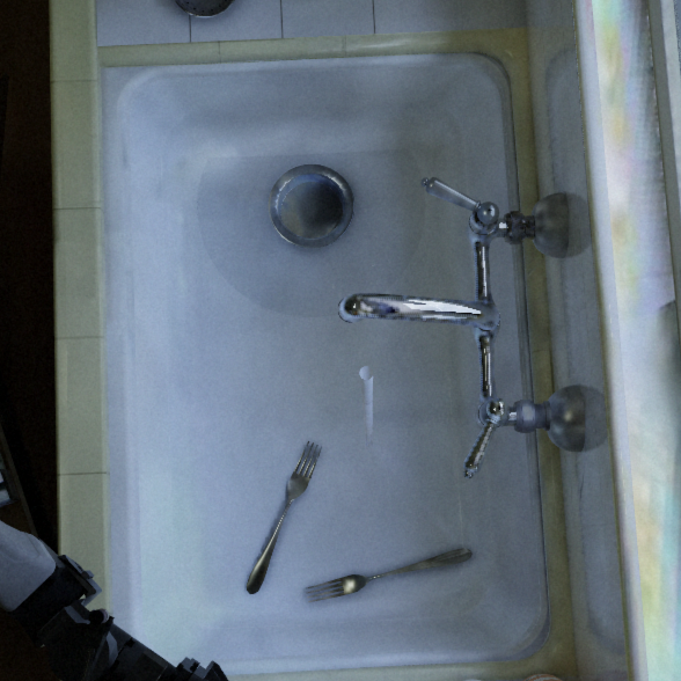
the fork at 351,585 camera depth	1.61 m
depth at point 257,628	1.57 m
dist point 44,63 to point 158,562	1.30 m
line length the tap handle at 437,188 to the faucet spout at 481,314	0.14 m
